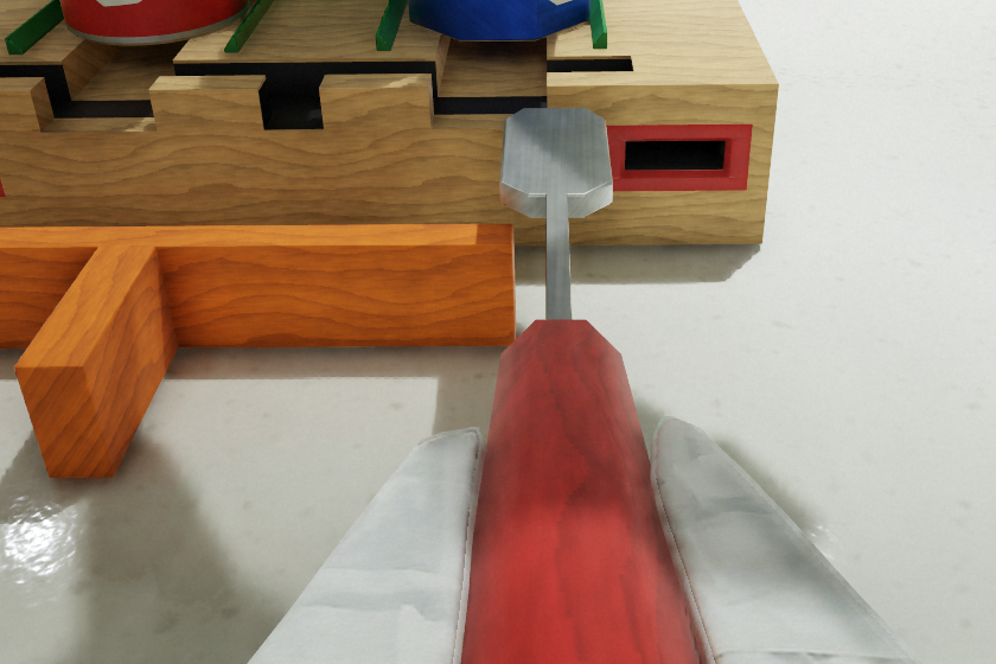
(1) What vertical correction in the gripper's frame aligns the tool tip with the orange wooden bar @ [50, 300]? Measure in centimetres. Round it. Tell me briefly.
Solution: It's 2 cm down in the gripper's frame.
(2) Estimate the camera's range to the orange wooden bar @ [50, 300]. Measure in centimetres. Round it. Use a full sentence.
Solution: The camera sees the orange wooden bar at a depth of 26 cm.
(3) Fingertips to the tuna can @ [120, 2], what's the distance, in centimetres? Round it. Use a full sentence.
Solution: Right now, the tuna can @ [120, 2] is 23 cm from the gripper tips.
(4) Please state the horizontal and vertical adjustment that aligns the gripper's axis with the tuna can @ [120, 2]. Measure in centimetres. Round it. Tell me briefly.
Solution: Move the gripper 12 cm left and 4 cm up.
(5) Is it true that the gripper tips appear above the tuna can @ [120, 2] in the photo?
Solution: No.
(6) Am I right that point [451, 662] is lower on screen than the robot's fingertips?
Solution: Yes.
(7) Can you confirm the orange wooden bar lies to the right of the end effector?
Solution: no
